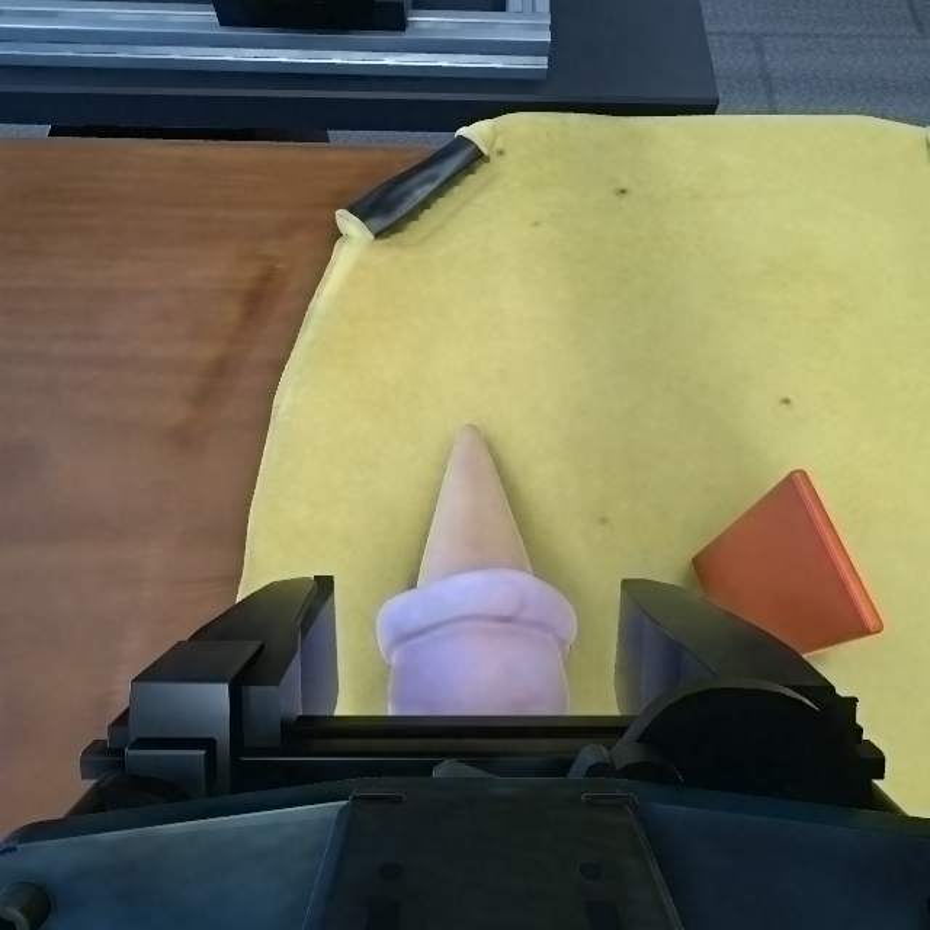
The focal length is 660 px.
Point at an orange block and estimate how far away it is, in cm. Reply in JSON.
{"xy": [760, 561], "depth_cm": 13.2}
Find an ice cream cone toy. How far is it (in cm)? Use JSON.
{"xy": [435, 637], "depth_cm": 12.4}
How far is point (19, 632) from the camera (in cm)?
16.2
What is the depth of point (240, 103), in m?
0.325
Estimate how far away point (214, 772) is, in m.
0.077
